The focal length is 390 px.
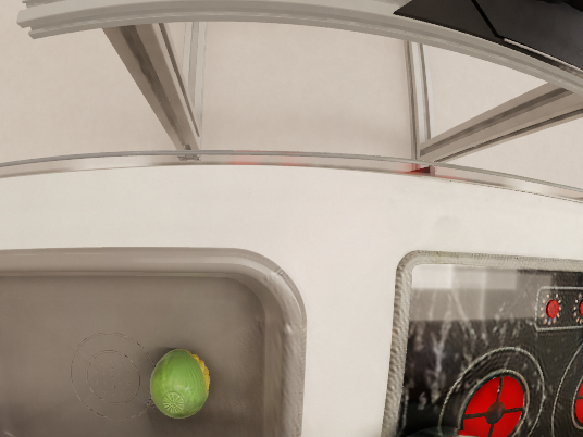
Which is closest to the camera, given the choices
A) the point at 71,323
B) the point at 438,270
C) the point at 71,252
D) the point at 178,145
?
the point at 71,252

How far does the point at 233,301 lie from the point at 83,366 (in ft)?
0.383

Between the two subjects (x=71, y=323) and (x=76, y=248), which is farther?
(x=71, y=323)

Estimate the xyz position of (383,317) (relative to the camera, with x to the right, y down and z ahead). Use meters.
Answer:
(0.051, 0.053, 0.208)

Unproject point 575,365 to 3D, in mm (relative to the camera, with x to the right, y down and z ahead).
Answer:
(214, 95, 224)

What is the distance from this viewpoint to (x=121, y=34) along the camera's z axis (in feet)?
0.880

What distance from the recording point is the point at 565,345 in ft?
0.732

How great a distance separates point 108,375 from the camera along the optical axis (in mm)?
232

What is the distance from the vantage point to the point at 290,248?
0.202 meters

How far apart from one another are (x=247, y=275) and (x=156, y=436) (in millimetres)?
148

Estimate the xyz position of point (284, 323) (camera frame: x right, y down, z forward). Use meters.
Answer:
(-0.003, 0.053, 0.195)

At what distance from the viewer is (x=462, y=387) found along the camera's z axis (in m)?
0.209

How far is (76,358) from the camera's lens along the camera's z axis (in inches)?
9.04

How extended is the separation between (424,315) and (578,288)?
0.132 meters

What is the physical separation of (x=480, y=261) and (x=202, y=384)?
0.179 metres

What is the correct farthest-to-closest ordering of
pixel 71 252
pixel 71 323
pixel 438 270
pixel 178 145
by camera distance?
pixel 178 145
pixel 71 323
pixel 438 270
pixel 71 252

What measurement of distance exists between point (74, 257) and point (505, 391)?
0.888ft

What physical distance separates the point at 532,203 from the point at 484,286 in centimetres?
6.8

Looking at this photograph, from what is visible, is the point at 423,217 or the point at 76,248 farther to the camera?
the point at 423,217

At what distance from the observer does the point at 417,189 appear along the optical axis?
0.215 m

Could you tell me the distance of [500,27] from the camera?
16.6 cm

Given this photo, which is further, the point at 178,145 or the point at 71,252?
the point at 178,145

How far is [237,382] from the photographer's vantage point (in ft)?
0.804
